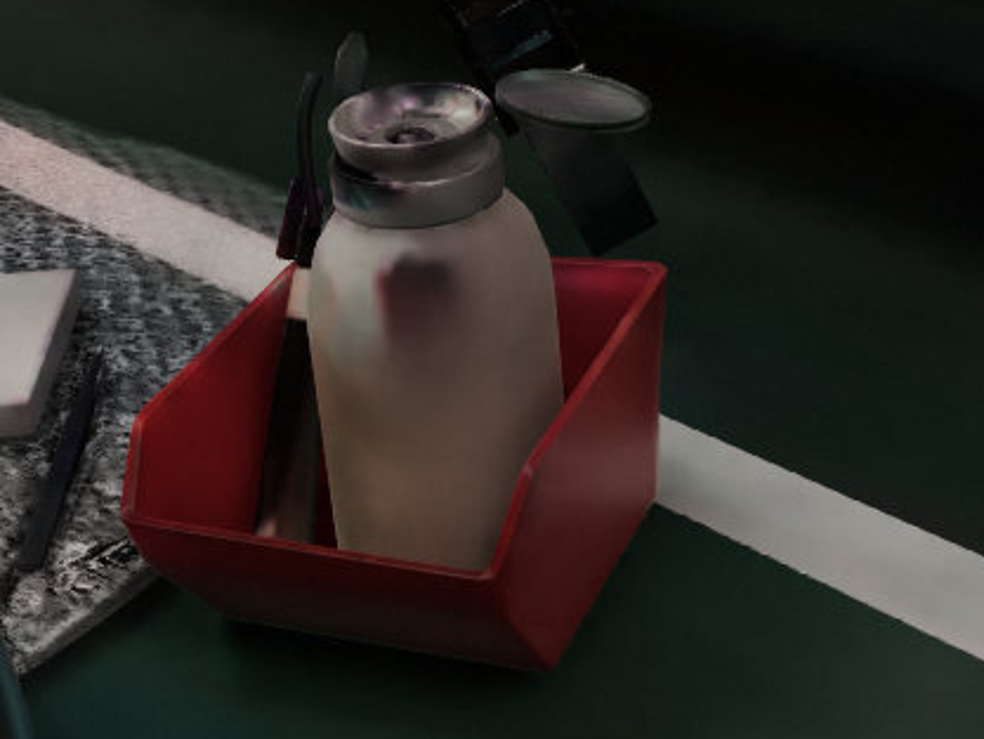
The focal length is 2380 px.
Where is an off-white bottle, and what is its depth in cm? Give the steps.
Pixel: (433, 173)
Edge pixels: (328, 166), (500, 144)
Span in the image = sqrt((500 - 328)**2 + (166 - 144)**2) = 173 px
Physical span ~ 4.1 cm
Distance from the camera = focal length * physical span / span in the image = 2380 * 4.1 / 173 = 56.4 cm
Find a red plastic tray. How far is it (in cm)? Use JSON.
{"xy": [204, 435], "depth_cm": 62.8}
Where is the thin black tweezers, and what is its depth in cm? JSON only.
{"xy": [48, 501], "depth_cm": 68.0}
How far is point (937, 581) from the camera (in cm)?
60.7
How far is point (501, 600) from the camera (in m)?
0.555
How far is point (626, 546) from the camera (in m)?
0.640
